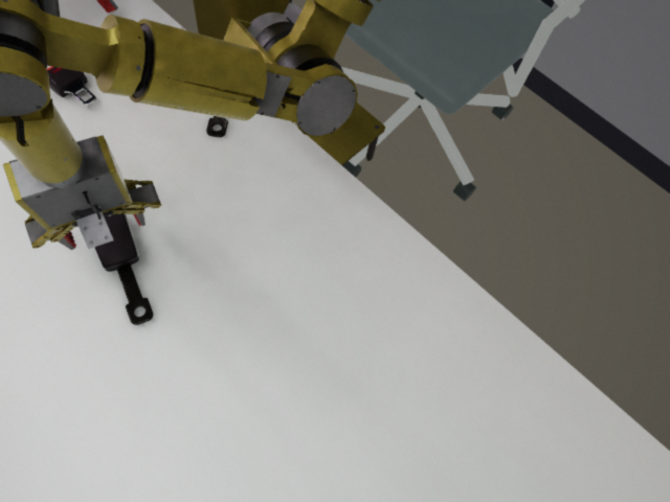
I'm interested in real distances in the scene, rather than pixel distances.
**Question:** How far off is the spot at pixel (343, 291) from the spot at pixel (107, 307)?
**Answer:** 0.31 metres

**Question:** In this image, is the black seat belt buckle near (118, 255) over 0.46 metres away from the camera?
**Answer:** Yep

**Question:** Distance to the spot at pixel (515, 53) exceeds distance to the spot at pixel (364, 391) by how much?
**Answer:** 0.67 metres

**Question:** Depth to the spot at pixel (202, 432), please.
**Answer:** 0.67 metres

